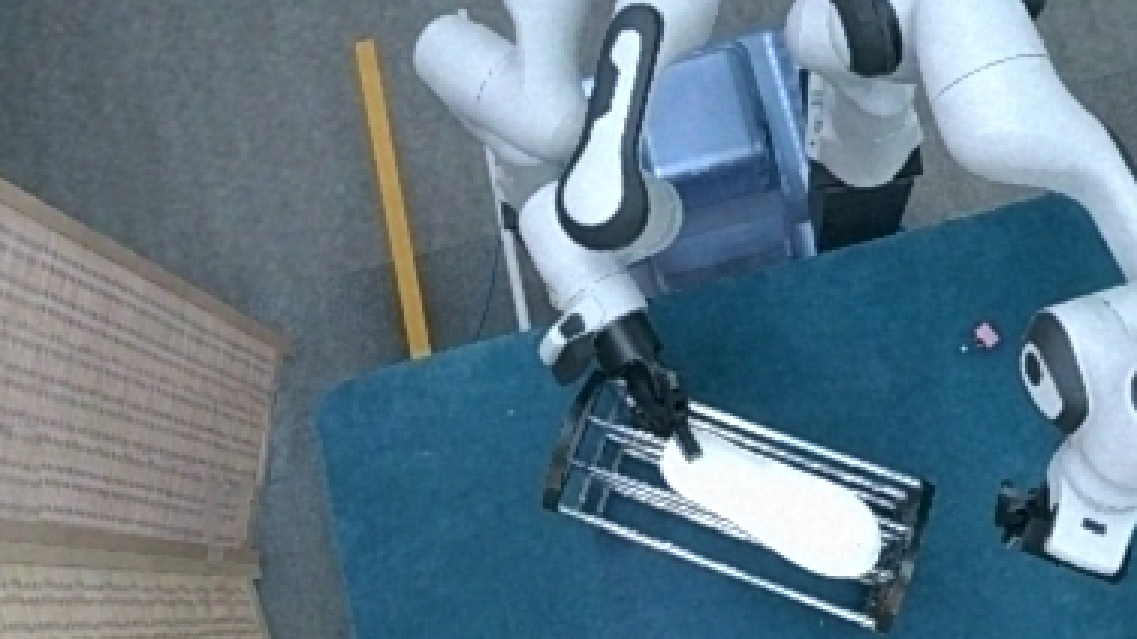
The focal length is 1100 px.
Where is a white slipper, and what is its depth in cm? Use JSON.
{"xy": [806, 513], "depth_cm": 125.6}
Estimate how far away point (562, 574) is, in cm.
165.0
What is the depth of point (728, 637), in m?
1.620
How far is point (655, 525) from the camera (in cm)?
165.7
